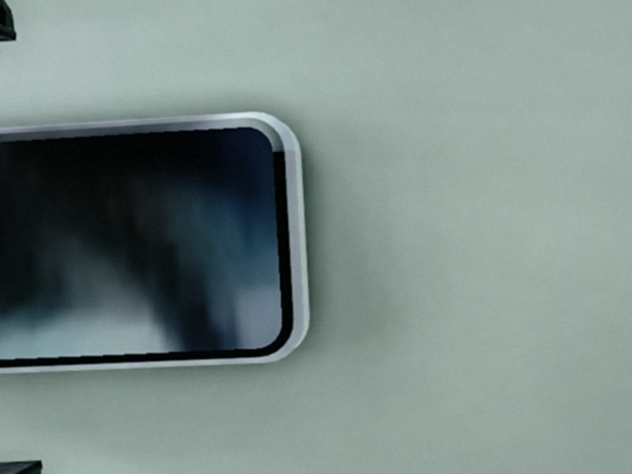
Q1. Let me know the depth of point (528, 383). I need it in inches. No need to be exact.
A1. 8 in.

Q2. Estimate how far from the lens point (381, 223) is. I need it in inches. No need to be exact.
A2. 8 in.

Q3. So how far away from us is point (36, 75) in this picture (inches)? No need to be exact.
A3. 8 in.

